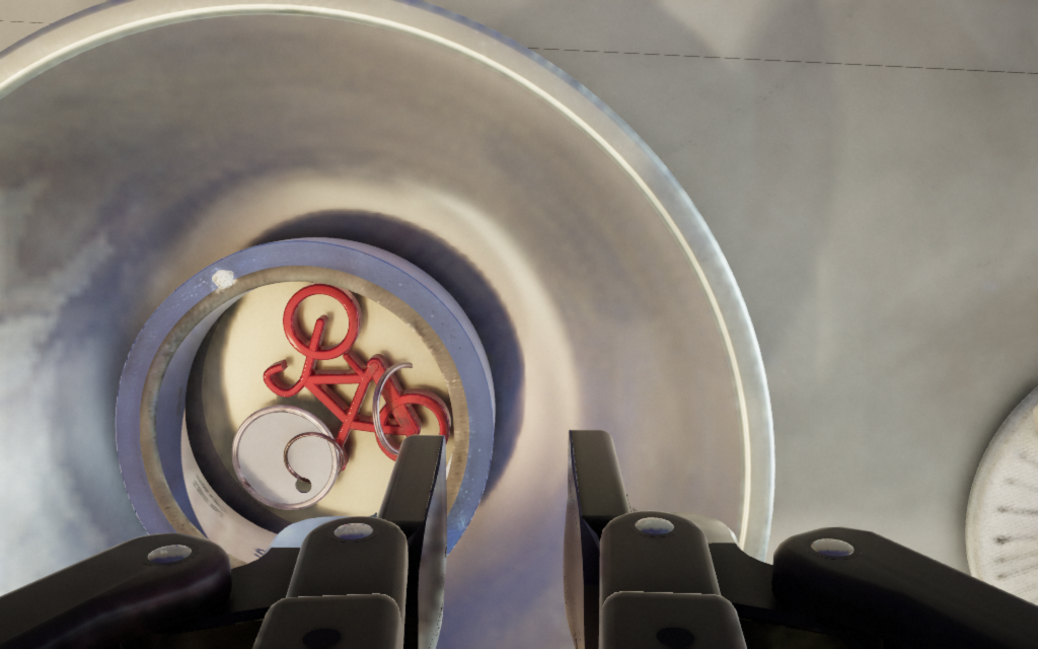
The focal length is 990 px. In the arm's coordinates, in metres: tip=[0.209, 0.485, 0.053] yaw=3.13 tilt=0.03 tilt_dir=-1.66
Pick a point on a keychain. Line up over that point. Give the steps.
Keychain: pixel (367, 373)
Where the gripper would land: (511, 351)
Gap right in the image ≈ -0.039 m
Gap up in the image ≈ -0.004 m
Image right, in the arm's axes = (cos(yaw), sin(yaw)) = (cos(3.13), sin(3.13)) = (-1.000, 0.012)
Image up, in the arm's axes = (-sin(yaw), cos(yaw)) = (-0.012, -1.000)
Move = gap right × image right + gap up × image up = -0.039 × (-1.000, 0.012) + (-0.004) × (-0.012, -1.000) = (0.039, 0.004) m
Goal = tip + move = (0.209, 0.485) + (0.039, 0.004) = (0.248, 0.489) m
Length of the move = √(0.039² + 0.004²) = 0.039 m
Lined up before the move (within 0.02 m)? 0.039 ≥ 0.02, so no
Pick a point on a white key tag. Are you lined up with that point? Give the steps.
White key tag: pixel (272, 464)
Where the gripper would land: (511, 351)
Gap right in the image ≈ -0.066 m
Gap up in the image ≈ -0.031 m
Image right, in the arm's axes = (cos(yaw), sin(yaw)) = (cos(3.13), sin(3.13)) = (-1.000, 0.012)
Image up, in the arm's axes = (-sin(yaw), cos(yaw)) = (-0.012, -1.000)
Move = gap right × image right + gap up × image up = -0.066 × (-1.000, 0.012) + (-0.031) × (-0.012, -1.000) = (0.066, 0.030) m
Goal = tip + move = (0.209, 0.485) + (0.066, 0.030) = (0.275, 0.515) m
Length of the move = √(0.066² + 0.030²) = 0.072 m
Lined up (within 0.02 m)? 0.072 ≥ 0.02, so no
